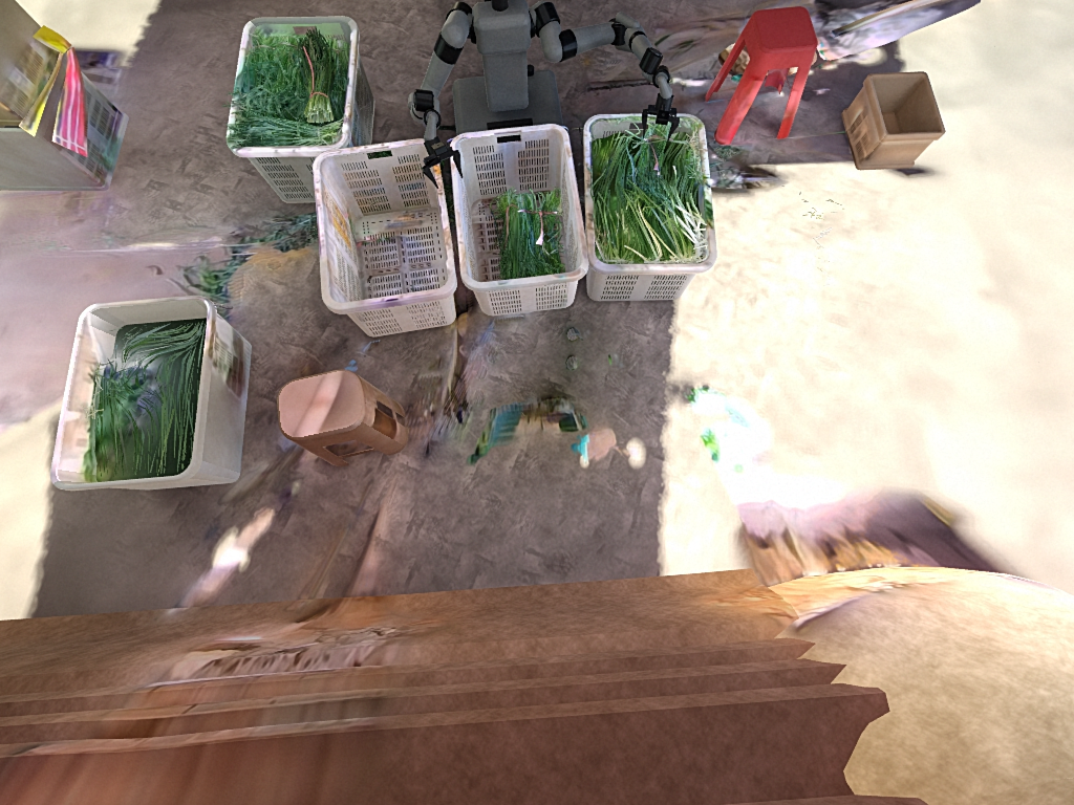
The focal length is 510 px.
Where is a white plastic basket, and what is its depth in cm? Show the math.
Location: (560, 167)
Opposite edges: (509, 127), (529, 312)
Size in pixels = √((529 − 509)² + (312 − 127)²) = 186 px
Actual size ≈ 72.6 cm
Distance = focal length × actual size ÷ size in pixels = 510 × 72.6 ÷ 186 = 199.1 cm
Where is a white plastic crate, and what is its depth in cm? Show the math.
Location: (338, 252)
Opposite edges: (371, 144), (395, 333)
Size in pixels = √((395 − 371)² + (333 − 144)²) = 191 px
Actual size ≈ 73.3 cm
Distance = focal length × actual size ÷ size in pixels = 510 × 73.3 ÷ 191 = 195.7 cm
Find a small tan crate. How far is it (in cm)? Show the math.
Location: (876, 142)
Opposite edges: (880, 73), (905, 168)
Size in pixels = √((905 − 880)² + (168 − 73)²) = 98 px
Actual size ≈ 43.0 cm
Distance = focal length × actual size ÷ size in pixels = 510 × 43.0 ÷ 98 = 223.8 cm
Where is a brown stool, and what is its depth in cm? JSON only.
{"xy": [313, 411], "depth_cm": 162.4}
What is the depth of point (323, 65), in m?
2.065
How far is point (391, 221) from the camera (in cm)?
231.4
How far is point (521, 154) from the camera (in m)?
2.193
